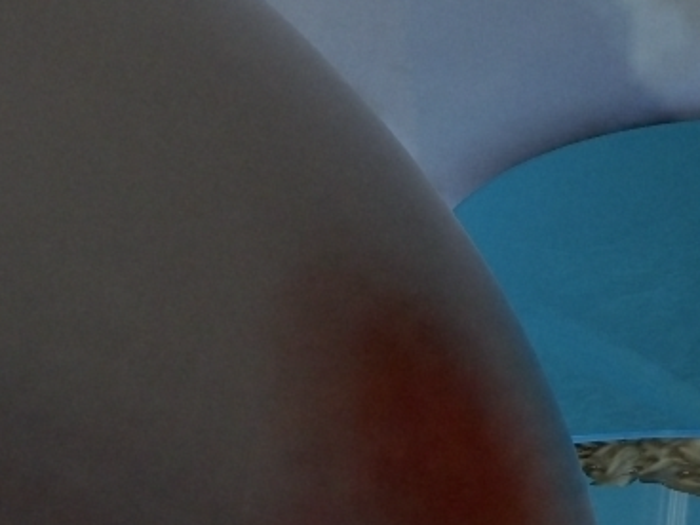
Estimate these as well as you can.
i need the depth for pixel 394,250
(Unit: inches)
5.0 inches
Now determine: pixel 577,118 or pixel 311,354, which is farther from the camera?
pixel 577,118
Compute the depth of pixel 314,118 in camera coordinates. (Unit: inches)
5.1 inches
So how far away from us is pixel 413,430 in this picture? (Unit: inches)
4.7 inches
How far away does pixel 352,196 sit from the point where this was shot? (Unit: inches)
5.0 inches
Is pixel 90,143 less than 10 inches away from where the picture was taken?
yes
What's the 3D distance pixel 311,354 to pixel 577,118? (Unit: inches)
7.2 inches
